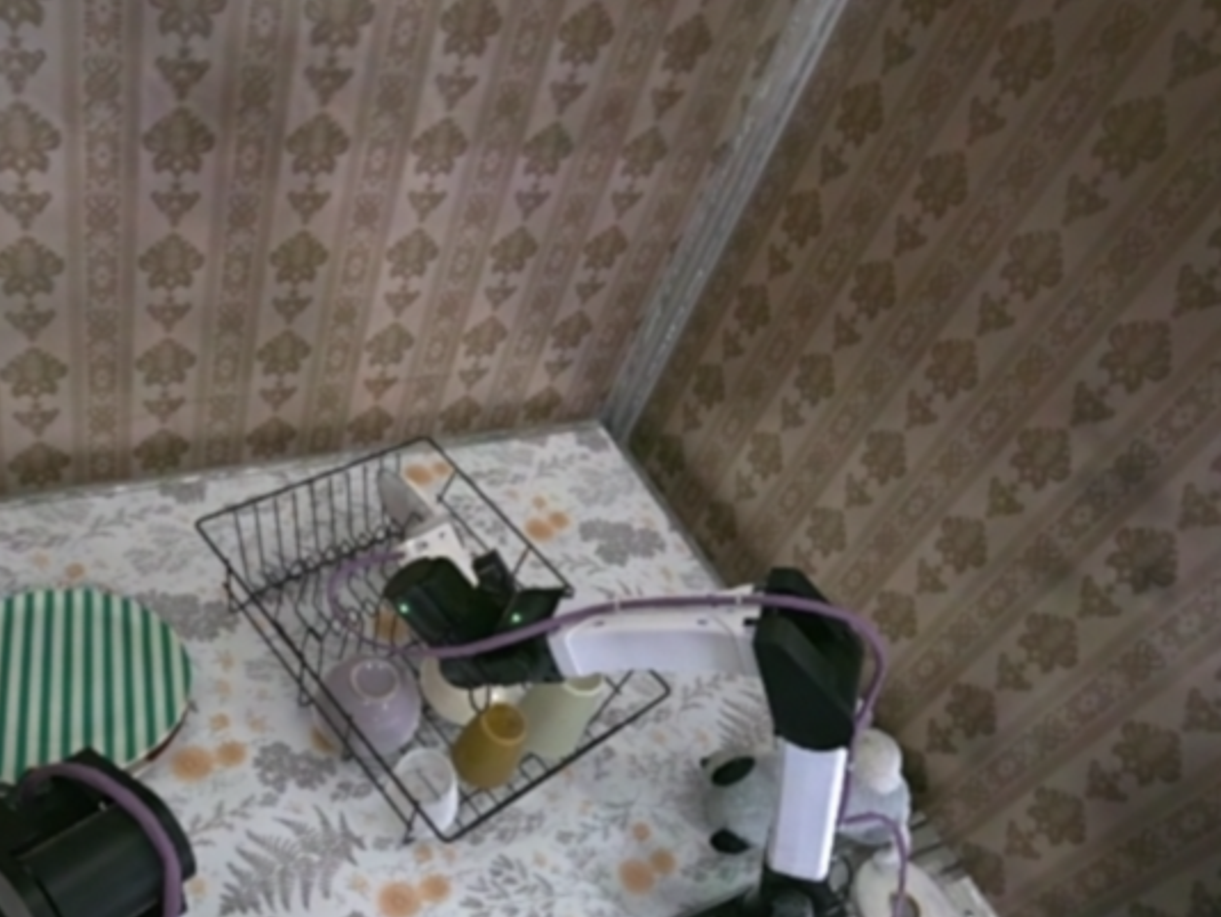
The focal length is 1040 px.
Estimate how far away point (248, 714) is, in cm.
111.0
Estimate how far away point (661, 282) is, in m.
1.463
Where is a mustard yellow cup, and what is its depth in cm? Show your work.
Location: (499, 726)
Edges: (462, 778), (524, 715)
Span in pixels = sqrt((524 - 462)^2 + (778 - 715)^2) = 88 px
Actual span: about 9.7 cm
Depth = focal length * actual span / span in pixels = 1040 * 9.7 / 88 = 114.6 cm
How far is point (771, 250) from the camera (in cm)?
133.1
